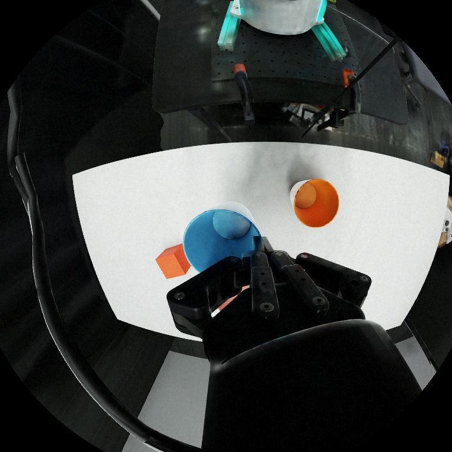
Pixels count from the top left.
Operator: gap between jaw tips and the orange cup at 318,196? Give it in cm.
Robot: ~21.0 cm
